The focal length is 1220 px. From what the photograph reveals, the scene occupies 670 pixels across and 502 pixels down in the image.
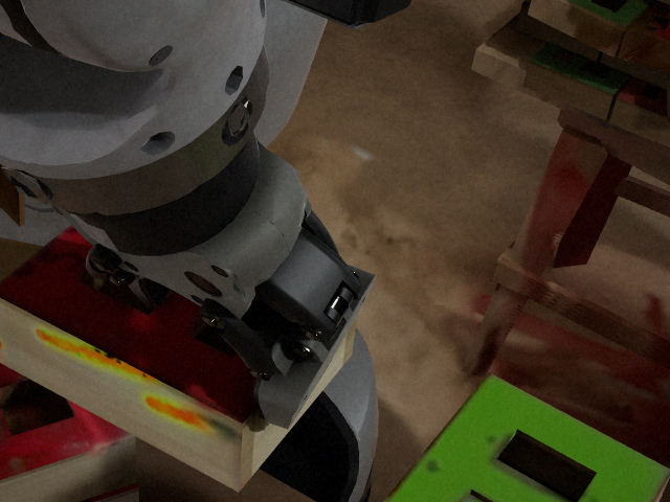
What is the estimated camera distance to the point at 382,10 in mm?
393

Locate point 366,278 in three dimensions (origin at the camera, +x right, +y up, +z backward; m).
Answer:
(0.011, -0.009, -0.411)

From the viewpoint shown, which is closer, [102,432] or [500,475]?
[500,475]

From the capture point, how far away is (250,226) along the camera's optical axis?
33.8 centimetres

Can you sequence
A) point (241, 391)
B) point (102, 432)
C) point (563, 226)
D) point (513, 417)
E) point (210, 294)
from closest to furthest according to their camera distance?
point (210, 294) < point (241, 391) < point (513, 417) < point (102, 432) < point (563, 226)

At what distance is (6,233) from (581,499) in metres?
0.677

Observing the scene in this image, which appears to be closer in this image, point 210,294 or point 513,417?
point 210,294

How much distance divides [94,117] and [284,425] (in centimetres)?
16.9

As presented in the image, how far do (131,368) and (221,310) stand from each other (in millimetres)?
73

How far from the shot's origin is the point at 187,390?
0.417m

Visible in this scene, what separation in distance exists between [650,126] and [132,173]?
4.002 ft

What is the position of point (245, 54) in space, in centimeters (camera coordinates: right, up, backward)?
(-2.0, 4.5, -27.6)

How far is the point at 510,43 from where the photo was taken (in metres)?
1.520

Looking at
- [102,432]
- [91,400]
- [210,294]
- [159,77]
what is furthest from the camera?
[102,432]

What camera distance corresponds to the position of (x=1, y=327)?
0.454m

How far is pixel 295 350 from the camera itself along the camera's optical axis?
0.393 meters

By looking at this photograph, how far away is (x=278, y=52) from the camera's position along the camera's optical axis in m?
0.870

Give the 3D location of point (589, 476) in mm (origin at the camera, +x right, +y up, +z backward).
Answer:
(102, -90, -488)

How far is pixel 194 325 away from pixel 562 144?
3.781ft

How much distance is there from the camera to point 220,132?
29.0 centimetres

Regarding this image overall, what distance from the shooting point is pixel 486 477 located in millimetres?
461

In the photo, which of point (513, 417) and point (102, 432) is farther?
point (102, 432)
